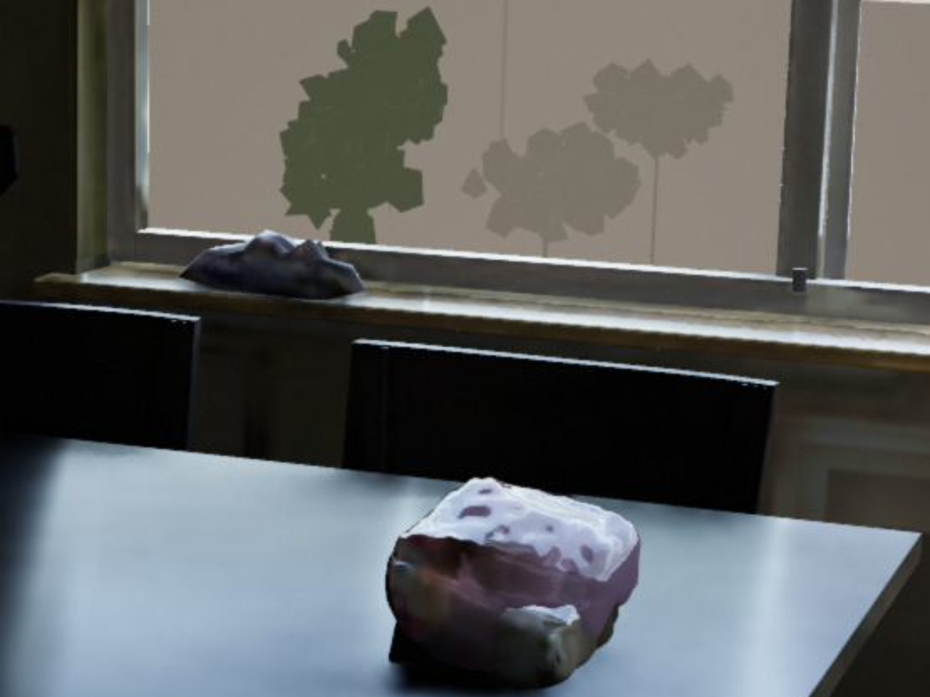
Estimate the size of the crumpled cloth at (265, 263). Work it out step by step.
Real size ~ 19.4 cm
Opposite edges: (199, 256), (356, 273)
Size in the image = sqrt((356 - 199)**2 + (273 - 256)**2) = 158 px
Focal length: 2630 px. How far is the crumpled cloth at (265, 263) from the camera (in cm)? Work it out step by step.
Distance from the camera = focal length * real size / size in the image = 2630 * 19.4 / 158 = 322.9 cm
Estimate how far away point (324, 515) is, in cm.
240.3
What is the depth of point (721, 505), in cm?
248.2
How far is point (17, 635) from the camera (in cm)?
200.1
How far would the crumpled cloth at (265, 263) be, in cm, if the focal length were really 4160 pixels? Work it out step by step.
Distance from the camera = focal length * real size / size in the image = 4160 * 19.4 / 158 = 510.8 cm
